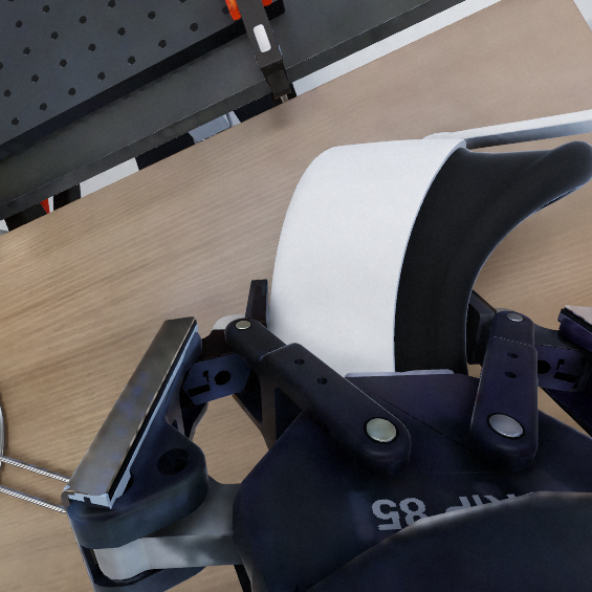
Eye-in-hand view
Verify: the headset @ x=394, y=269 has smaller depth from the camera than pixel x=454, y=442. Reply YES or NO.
NO.
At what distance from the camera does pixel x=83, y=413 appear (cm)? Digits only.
27.0
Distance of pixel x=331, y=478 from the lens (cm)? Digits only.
7.4
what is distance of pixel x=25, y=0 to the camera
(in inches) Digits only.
10.8
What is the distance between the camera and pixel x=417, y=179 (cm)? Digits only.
13.2
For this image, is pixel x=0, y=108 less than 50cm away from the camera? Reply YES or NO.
YES.
